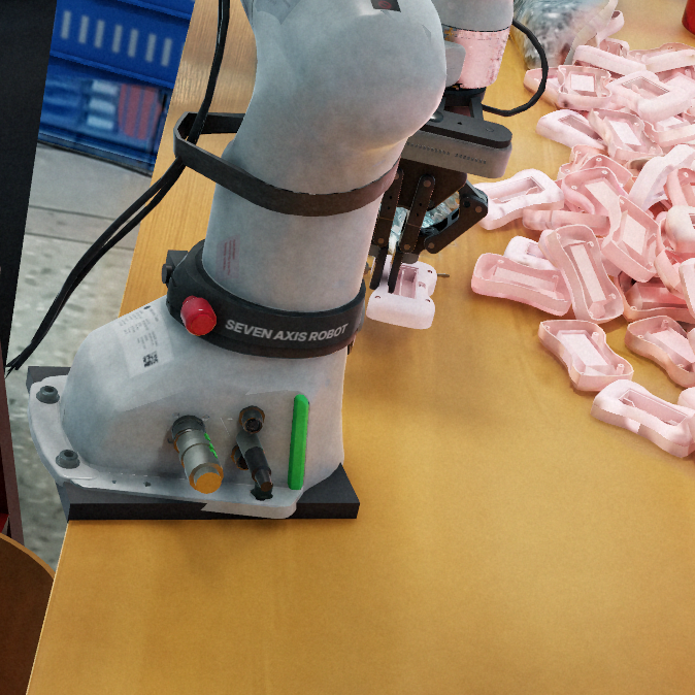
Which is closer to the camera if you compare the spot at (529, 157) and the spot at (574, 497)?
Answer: spot at (574, 497)
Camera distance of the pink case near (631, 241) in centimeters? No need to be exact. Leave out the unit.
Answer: 193
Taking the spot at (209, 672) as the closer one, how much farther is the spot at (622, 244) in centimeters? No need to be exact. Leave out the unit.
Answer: 51
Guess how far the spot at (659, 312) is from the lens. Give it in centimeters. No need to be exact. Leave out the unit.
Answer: 191
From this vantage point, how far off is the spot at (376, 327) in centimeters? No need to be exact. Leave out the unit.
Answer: 183
